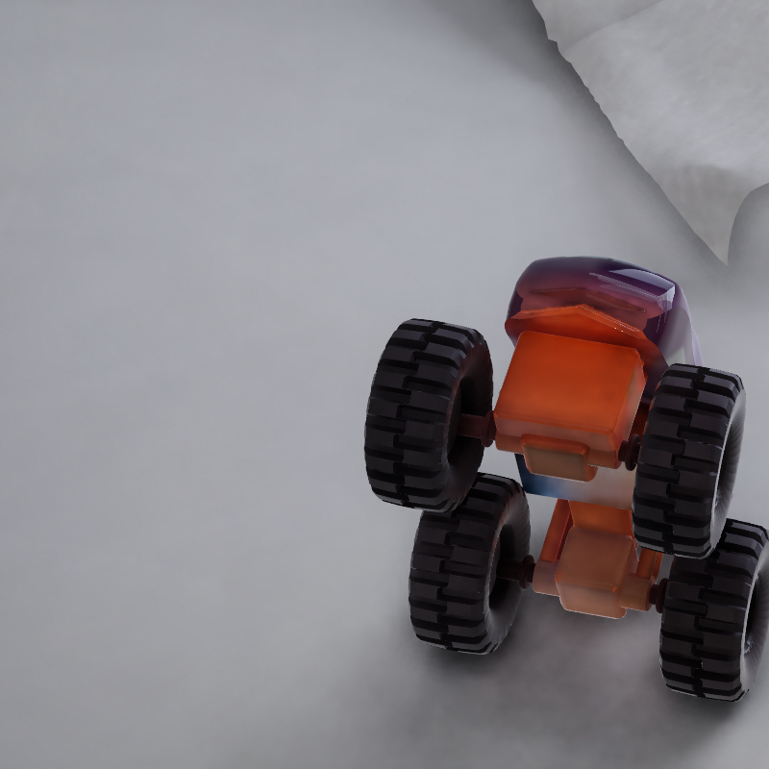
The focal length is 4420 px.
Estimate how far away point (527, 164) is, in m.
0.786
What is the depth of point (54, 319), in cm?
76.0
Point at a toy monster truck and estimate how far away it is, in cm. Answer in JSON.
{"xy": [602, 385], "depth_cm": 64.5}
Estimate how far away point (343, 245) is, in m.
0.771
